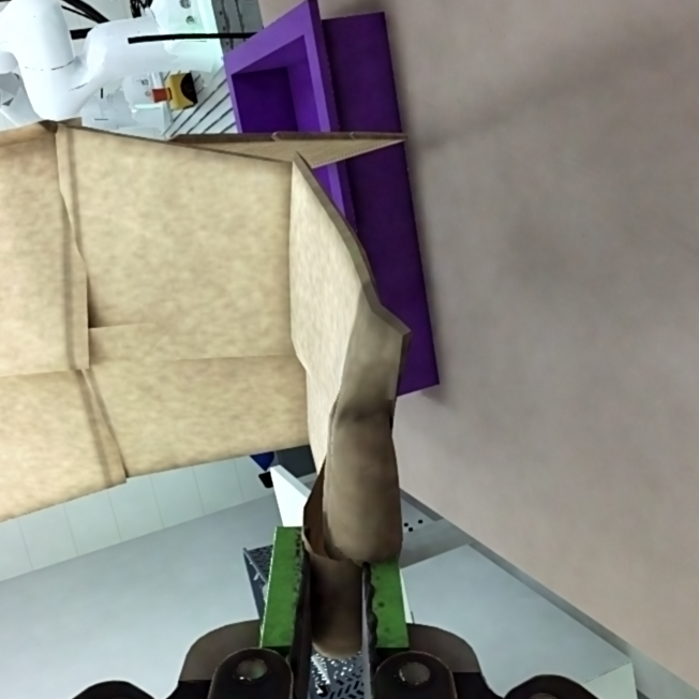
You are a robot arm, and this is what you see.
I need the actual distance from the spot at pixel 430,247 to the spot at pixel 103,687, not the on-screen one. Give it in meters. Looks like 0.584 m.
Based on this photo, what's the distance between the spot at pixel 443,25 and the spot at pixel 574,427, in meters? Around 0.295 m, point to point.
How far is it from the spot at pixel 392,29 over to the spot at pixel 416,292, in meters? Somewhere around 0.215 m.
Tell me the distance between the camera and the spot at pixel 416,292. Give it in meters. Roughly 0.700 m from the viewpoint.
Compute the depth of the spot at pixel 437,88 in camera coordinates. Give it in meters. It's about 0.595 m away.
